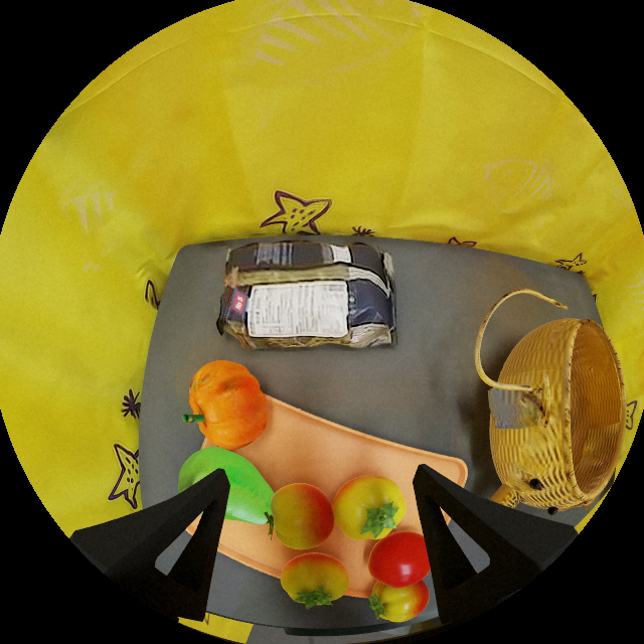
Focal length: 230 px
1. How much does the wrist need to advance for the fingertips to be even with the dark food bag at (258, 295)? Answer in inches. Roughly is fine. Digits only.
6
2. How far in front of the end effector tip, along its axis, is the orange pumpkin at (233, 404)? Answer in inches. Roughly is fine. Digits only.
3
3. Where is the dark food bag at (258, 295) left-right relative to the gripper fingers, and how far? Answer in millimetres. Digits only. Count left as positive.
65
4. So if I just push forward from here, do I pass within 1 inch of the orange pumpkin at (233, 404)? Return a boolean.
false
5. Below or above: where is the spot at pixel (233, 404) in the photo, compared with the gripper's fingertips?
above
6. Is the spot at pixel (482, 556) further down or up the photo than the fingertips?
down
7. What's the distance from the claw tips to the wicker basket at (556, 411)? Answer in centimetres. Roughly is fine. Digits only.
20
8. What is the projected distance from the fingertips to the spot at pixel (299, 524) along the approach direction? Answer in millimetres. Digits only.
29
